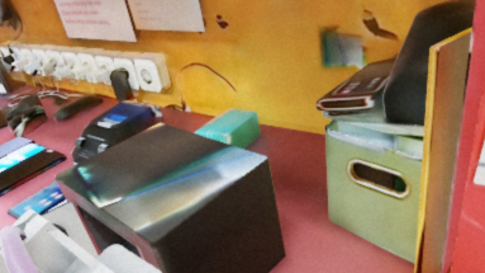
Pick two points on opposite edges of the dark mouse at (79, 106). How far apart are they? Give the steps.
Real size ≈ 14.3 cm
Edge pixels: (54, 119), (100, 96)
Size in pixels = √((100 - 54)² + (119 - 96)²) = 51 px
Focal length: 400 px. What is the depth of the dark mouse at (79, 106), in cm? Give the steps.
Depth = focal length · real size / size in pixels = 400 · 14.3 / 51 = 112.2 cm
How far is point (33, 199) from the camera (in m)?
0.746
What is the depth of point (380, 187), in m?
0.485
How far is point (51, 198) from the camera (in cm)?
74.0
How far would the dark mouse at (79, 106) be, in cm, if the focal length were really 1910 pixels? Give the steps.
Depth = focal length · real size / size in pixels = 1910 · 14.3 / 51 = 535.5 cm
